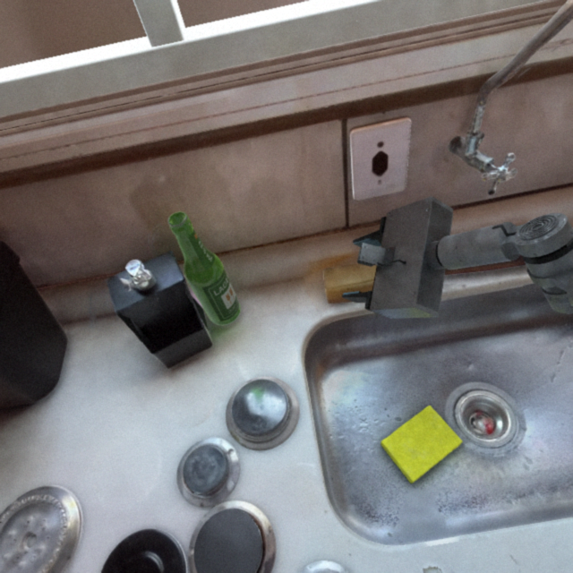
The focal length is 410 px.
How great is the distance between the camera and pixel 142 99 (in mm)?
489

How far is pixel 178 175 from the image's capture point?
577mm

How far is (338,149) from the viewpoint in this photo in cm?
57.6

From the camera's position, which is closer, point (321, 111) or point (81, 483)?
point (321, 111)

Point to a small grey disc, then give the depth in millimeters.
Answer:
(208,466), 550 millimeters

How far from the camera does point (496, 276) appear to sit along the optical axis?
2.257 feet

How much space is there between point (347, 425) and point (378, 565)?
0.805 feet

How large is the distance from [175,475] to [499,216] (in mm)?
653

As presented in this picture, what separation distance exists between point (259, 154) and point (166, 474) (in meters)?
0.464

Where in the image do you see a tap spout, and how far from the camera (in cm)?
(533, 47), 40.5 cm

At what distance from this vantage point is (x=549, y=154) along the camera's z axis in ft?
2.070

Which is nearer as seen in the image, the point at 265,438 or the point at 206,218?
the point at 265,438

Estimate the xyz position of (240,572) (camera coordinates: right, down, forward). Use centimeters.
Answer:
(-5.3, 33.0, 47.4)

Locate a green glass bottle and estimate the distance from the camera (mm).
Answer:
(200, 270), 586 mm

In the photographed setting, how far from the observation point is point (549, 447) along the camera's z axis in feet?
2.157

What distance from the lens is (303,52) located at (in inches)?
19.27

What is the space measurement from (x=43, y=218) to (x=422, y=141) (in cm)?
56.2

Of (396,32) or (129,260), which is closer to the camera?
(396,32)

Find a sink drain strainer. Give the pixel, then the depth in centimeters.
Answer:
(474, 420), 72.9 centimeters

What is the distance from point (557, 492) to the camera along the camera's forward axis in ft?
2.004

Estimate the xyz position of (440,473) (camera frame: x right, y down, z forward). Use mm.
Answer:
(246, 297, 653)

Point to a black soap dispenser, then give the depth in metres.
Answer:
[135,294], 0.580 metres
